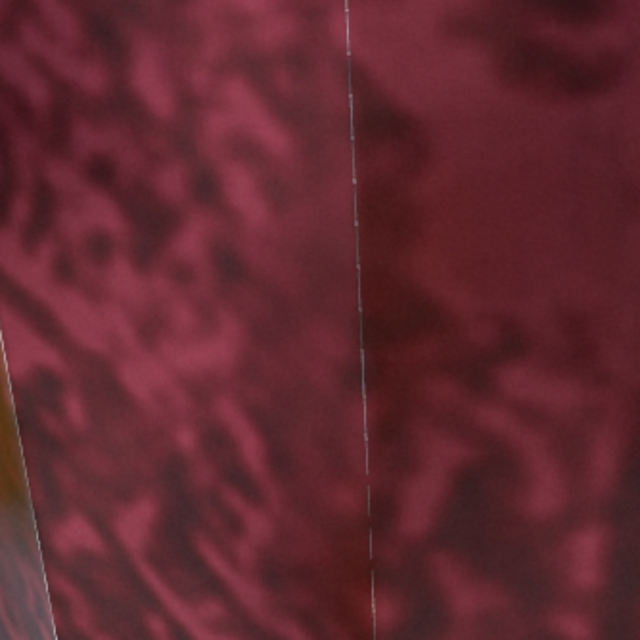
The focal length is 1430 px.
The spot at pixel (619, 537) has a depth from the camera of 87 millimetres.
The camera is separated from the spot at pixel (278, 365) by 88 millimetres.
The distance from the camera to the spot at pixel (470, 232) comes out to 80 millimetres.
